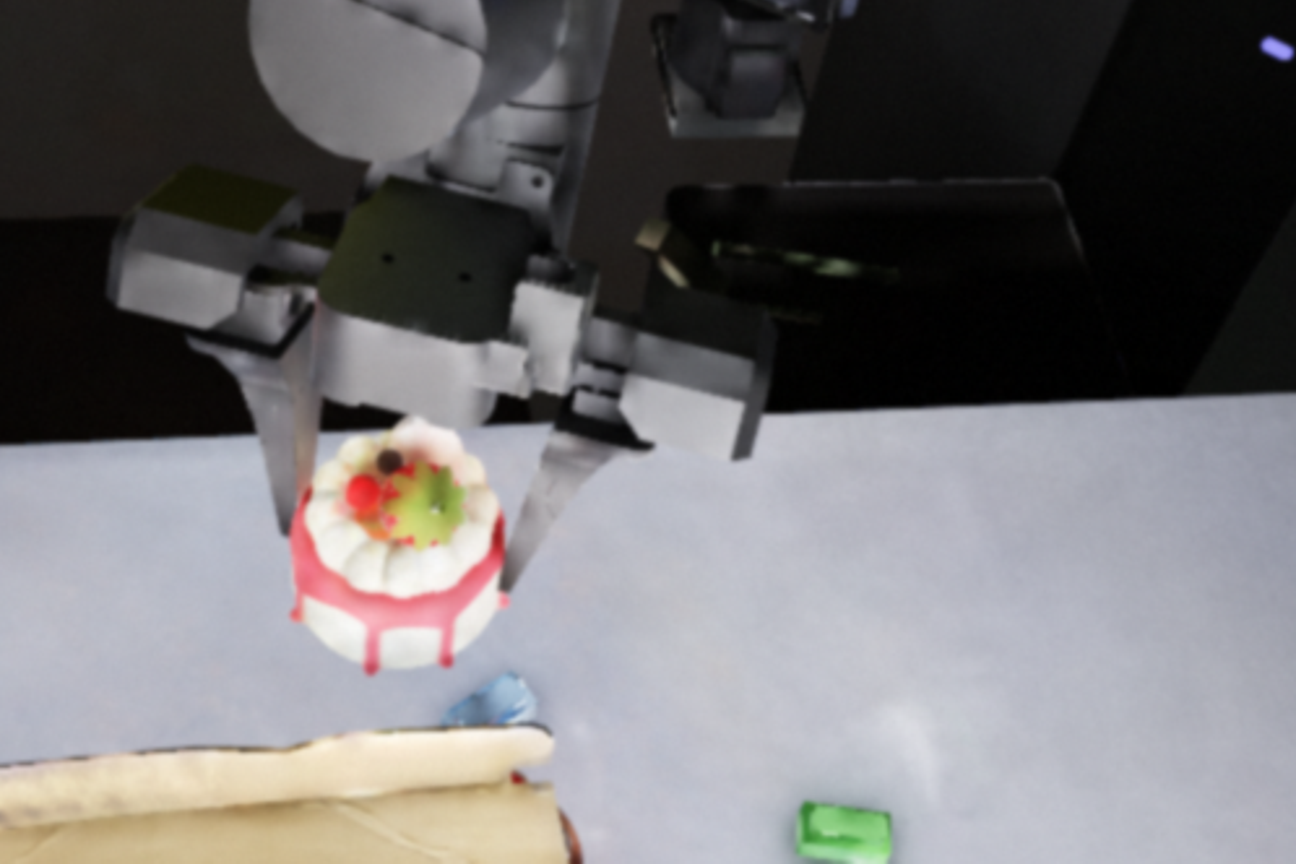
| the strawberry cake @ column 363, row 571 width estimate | 63 mm |
